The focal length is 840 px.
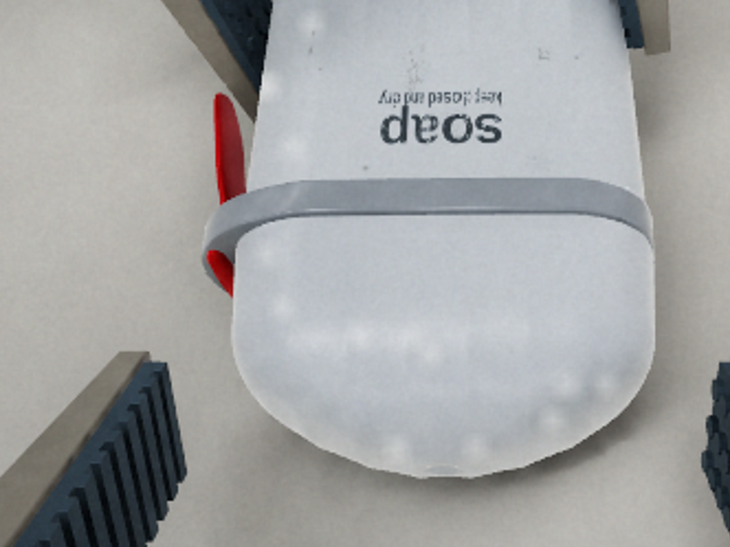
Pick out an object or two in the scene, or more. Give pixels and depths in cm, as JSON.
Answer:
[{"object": "white soap case lid", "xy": [471, 361], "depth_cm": 11.2}]

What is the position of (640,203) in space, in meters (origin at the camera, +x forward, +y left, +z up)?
(0.123, -0.042, 0.011)

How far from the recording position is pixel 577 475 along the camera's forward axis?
145 millimetres

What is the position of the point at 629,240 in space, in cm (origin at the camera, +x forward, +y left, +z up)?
(11.9, -3.9, 0.5)

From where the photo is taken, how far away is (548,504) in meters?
0.143

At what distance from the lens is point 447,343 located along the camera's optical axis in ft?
0.372

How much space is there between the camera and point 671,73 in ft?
0.582

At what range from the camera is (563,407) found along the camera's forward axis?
0.372 ft

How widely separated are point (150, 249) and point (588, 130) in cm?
9.3

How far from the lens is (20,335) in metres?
0.170

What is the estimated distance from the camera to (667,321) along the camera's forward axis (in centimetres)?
15.4

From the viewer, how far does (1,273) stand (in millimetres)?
177
